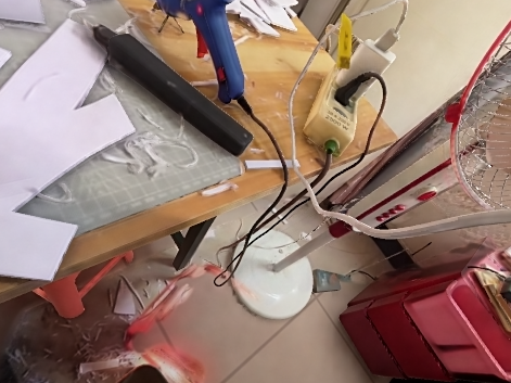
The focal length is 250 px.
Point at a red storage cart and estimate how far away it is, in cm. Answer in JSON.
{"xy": [387, 320], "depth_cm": 88.9}
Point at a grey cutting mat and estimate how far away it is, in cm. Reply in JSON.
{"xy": [107, 196], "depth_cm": 16.4}
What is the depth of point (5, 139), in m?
0.149
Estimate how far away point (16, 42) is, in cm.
18.7
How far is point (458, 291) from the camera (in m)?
0.764
